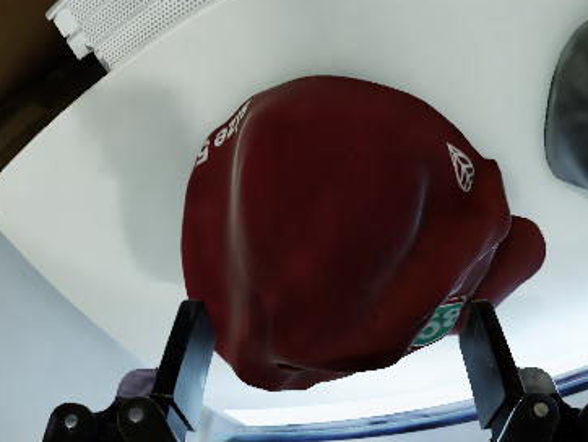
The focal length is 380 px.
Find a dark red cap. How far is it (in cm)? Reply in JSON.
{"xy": [377, 239], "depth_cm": 14.2}
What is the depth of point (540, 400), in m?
0.078
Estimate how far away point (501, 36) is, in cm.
16.2
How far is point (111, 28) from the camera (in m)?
0.317
